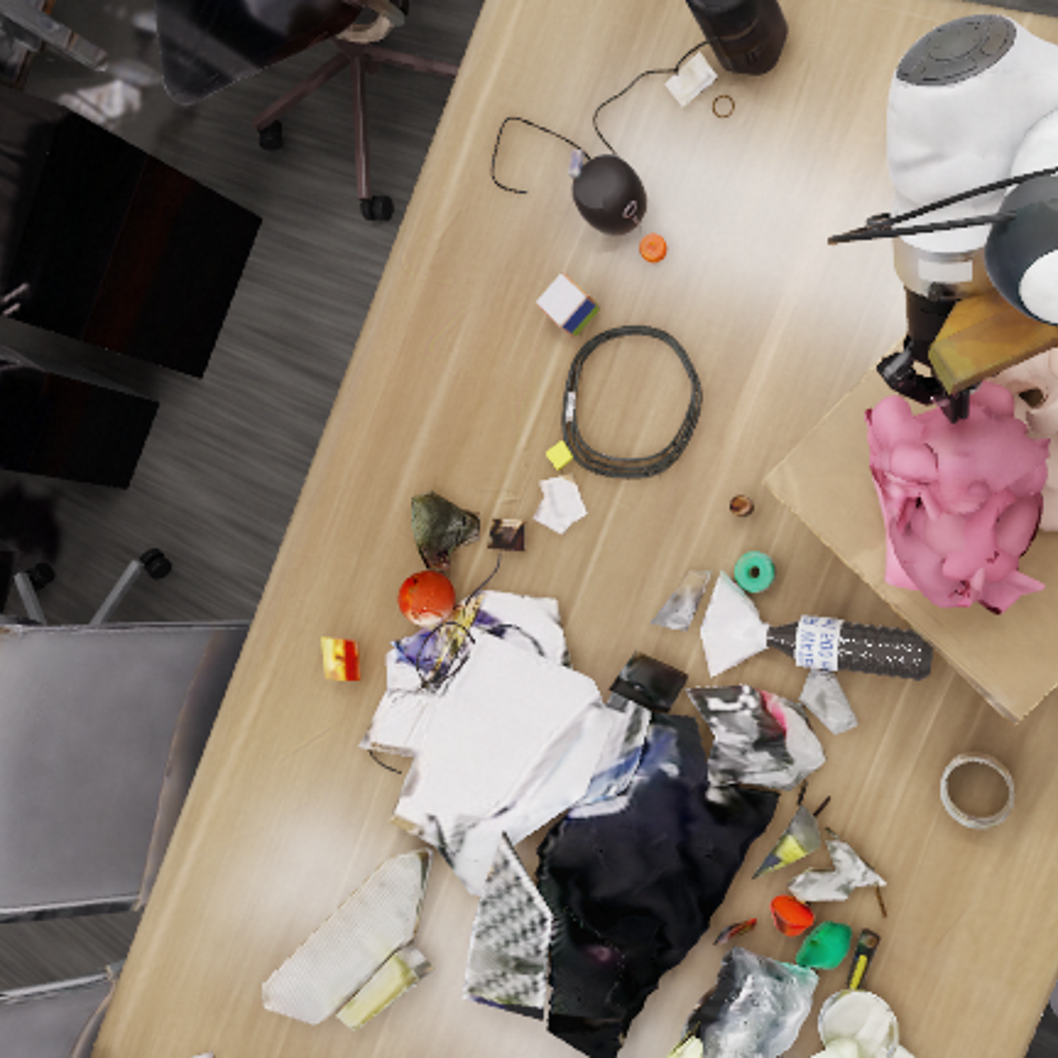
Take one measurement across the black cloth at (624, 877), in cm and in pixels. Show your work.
Real span ≈ 23.0 cm
Endpoints: (553, 826), (702, 933)
Span in the image = √((702 - 553)² + (933 - 826)²) = 183 px
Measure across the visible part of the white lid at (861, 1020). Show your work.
Real span ≈ 9.0 cm
Endpoints: (820, 1014), (898, 1027)
Span in the image = √((898 - 820)² + (1027 - 1014)²) = 79 px
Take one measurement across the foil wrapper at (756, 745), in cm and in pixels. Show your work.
Real span ≈ 12.3 cm
Endpoints: (756, 688), (756, 786)
Span in the image = 786 - 688 = 98 px
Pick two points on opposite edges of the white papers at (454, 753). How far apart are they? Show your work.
Real span ≈ 36.4 cm
Endpoints: (389, 816), (568, 646)
Span in the image = √((568 - 389)² + (816 - 646)²) = 247 px
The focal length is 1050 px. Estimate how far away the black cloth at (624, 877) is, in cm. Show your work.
Distance from the camera = focal length · real span / span in the image = 1050 · 23.0 / 183 = 132.0 cm
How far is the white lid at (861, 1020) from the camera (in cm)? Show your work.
Distance from the camera = focal length · real span / span in the image = 1050 · 9.0 / 79 = 119.6 cm
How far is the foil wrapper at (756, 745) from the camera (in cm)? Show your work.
Distance from the camera = focal length · real span / span in the image = 1050 · 12.3 / 98 = 131.8 cm
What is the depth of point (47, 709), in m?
1.551
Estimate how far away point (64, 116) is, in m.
2.057
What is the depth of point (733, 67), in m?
1.418
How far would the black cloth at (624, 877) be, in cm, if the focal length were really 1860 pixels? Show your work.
Distance from the camera = focal length · real span / span in the image = 1860 · 23.0 / 183 = 233.8 cm
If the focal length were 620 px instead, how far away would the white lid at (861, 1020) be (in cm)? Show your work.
Distance from the camera = focal length · real span / span in the image = 620 · 9.0 / 79 = 70.6 cm
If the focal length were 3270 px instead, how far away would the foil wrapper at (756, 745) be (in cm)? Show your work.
Distance from the camera = focal length · real span / span in the image = 3270 · 12.3 / 98 = 410.4 cm
